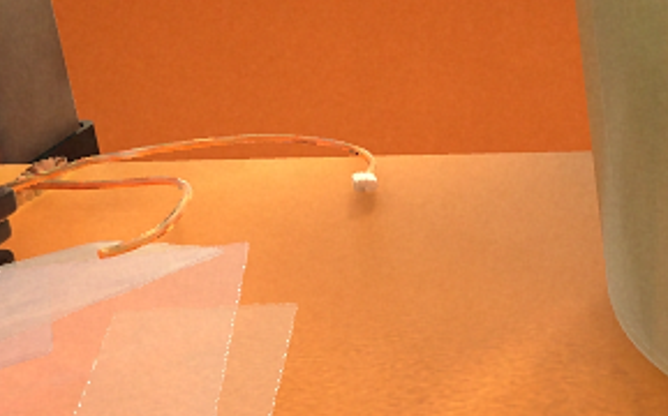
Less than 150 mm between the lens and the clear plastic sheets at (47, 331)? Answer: No.
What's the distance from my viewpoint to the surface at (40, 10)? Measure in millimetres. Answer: 814
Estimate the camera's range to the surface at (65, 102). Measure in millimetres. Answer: 846
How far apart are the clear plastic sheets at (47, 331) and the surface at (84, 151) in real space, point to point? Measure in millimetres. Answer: 587
